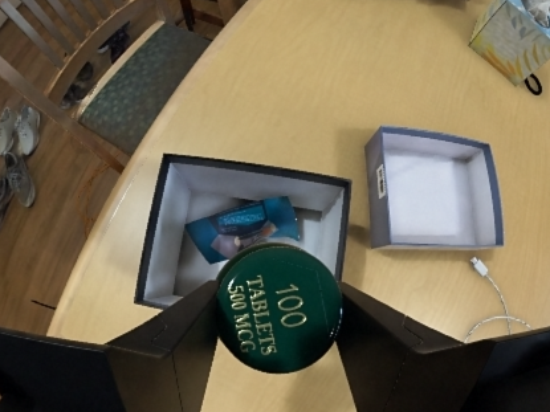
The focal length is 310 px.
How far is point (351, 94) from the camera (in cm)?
35.3
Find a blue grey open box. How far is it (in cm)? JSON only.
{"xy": [435, 184], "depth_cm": 33.7}
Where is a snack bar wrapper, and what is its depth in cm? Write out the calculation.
Pixel: (220, 232)
Opposite edges: (193, 243), (295, 215)
Size in the image = √((295 − 193)² + (243 − 215)²) = 106 px
Physical size ≈ 11.2 cm
Depth = focal length × physical size / size in the image = 310 × 11.2 / 106 = 32.8 cm
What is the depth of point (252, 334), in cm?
9.0
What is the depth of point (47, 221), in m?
1.137
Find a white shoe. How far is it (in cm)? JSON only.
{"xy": [8, 130], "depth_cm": 114.2}
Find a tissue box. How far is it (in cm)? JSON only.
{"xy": [520, 16], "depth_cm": 24.5}
